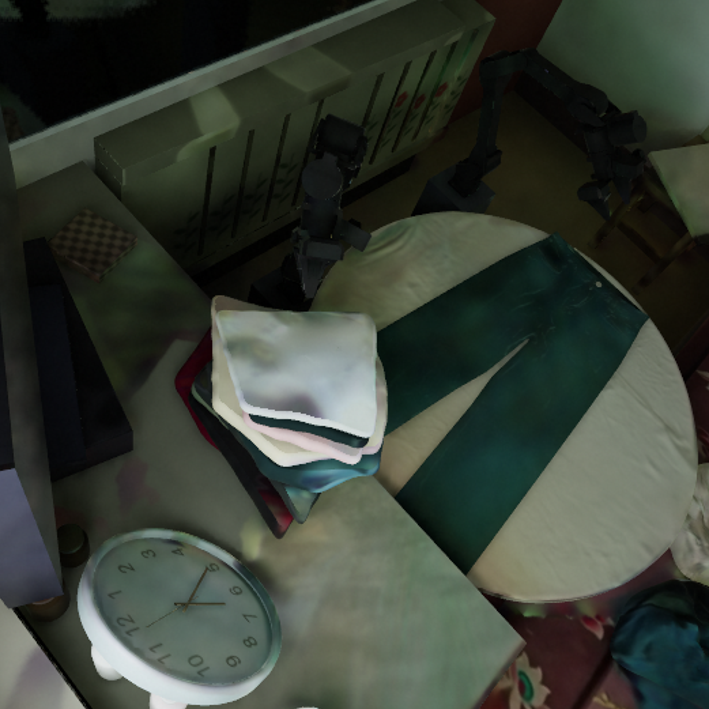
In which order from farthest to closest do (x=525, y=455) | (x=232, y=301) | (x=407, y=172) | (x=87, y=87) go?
(x=407, y=172) > (x=525, y=455) > (x=87, y=87) > (x=232, y=301)

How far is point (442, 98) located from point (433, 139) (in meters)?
0.211

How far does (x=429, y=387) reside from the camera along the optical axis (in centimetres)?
155.9

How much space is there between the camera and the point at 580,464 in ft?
5.140

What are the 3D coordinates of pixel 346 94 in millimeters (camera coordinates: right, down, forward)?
(-21, -721, 1951)

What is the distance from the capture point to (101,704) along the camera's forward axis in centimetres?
110.0

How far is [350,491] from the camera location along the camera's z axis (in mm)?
1355

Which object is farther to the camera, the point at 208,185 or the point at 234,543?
the point at 208,185

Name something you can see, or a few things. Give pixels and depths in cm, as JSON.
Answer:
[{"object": "round white clock", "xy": [176, 642], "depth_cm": 100.7}, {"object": "dark green trousers", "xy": [574, 370], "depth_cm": 168.2}, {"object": "wooden chair", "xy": [662, 185], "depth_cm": 257.9}]

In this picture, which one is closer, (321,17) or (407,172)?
(321,17)

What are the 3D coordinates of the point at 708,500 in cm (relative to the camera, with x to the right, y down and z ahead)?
(83.0, 34.0, 164.1)

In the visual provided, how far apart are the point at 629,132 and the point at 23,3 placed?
3.768 feet

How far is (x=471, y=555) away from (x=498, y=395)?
0.373 meters

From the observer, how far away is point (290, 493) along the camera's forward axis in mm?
1197

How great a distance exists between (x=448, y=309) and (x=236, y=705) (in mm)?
937

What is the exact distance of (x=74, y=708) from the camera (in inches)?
38.76

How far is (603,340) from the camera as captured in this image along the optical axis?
1750mm

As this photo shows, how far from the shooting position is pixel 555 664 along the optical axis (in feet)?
4.569
